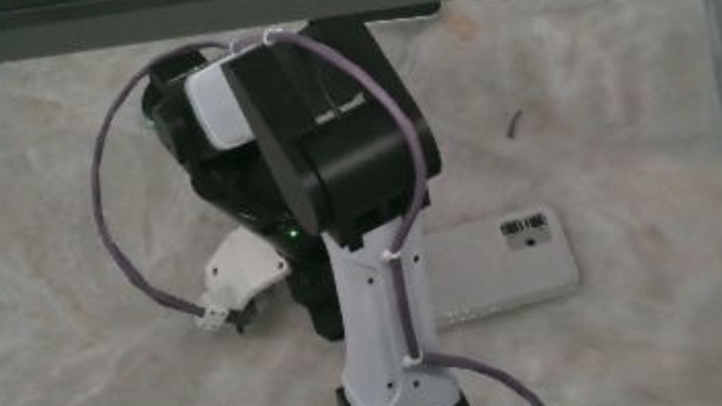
What distance separates point (628, 103) from the camera? [m] Reply in plain English.
=> Estimated at 4.52 metres.
Depth of point (593, 314) from the viewer? [m] Reply in plain English.
=> 4.40 metres from the camera.
Can you tell if point (316, 72) is more than 6 metres away from the camera? Reply YES or NO.
=> NO
Depth of point (628, 48) from the viewer? [m] Reply in plain English.
=> I'd say 4.55 metres.
Between point (628, 48) and point (316, 72), how far is it? [m] Reply in plain English.
=> My estimate is 0.59 metres.
